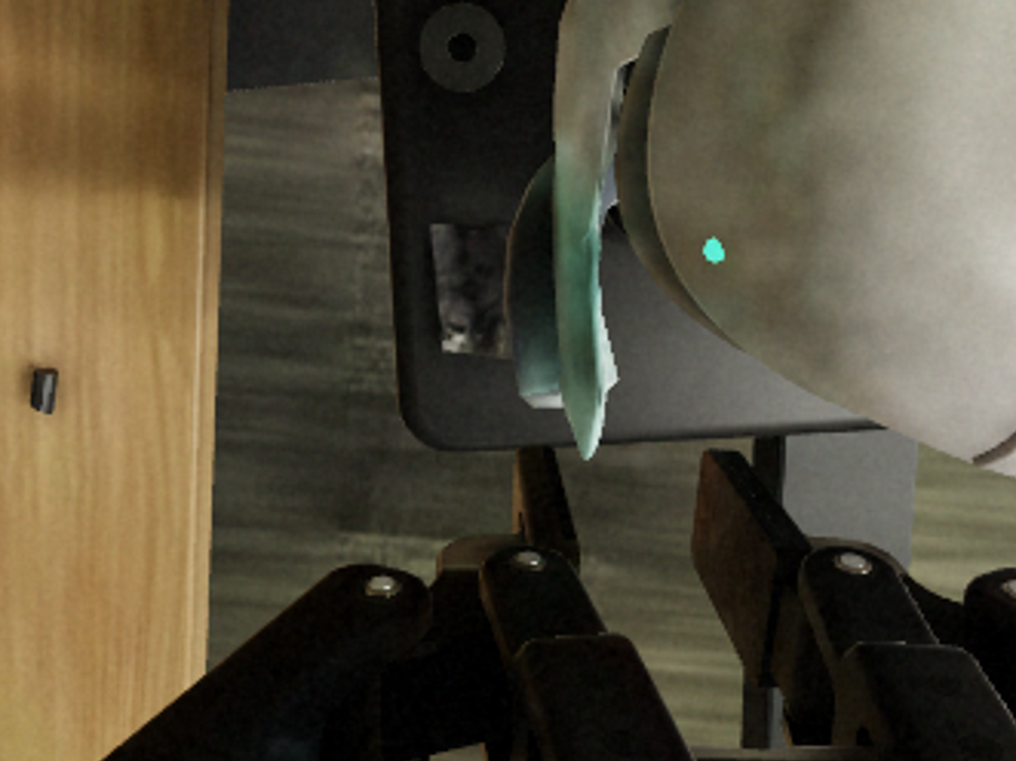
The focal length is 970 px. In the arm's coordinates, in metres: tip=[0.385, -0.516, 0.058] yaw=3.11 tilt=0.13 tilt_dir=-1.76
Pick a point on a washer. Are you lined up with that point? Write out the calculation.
Washer: at (434, 32)
Spot straight below the gripper: (594, 450)
Error right in the picture ~ -0.033 m
Error up in the picture ~ 0.095 m
Picture right, in the arm's axes = (cos(yaw), sin(yaw)) = (cos(3.11), sin(3.11)) = (-1.000, 0.032)
Picture up, in the arm's axes = (-sin(yaw), cos(yaw)) = (-0.032, -1.000)
Move = error right * picture right + error up * picture up = -0.033 * (-1.000, 0.032) + 0.095 * (-0.032, -1.000) = (0.030, -0.096) m
New position = tip + move = (0.385, -0.516) + (0.030, -0.096) = (0.415, -0.612) m
Length of the move = sqrt(0.030**2 + (-0.096)**2) = 0.101 m
Lined up (within 0.02 m)? 0.101 >= 0.02, so no
